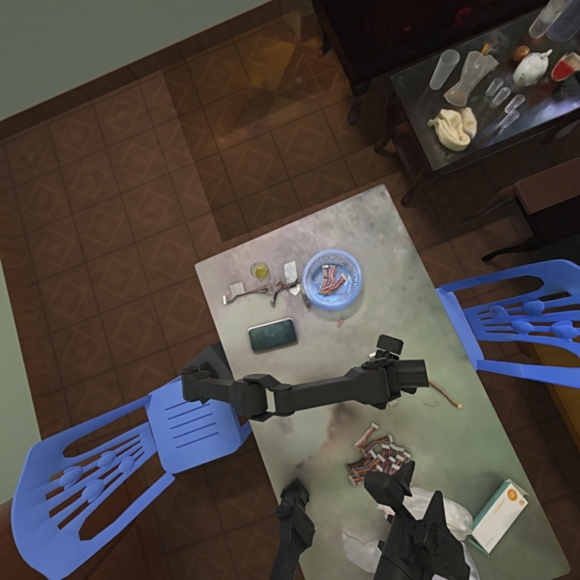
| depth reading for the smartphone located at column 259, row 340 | 79 cm. |
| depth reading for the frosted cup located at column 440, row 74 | 108 cm. |
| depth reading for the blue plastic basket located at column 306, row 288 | 76 cm. |
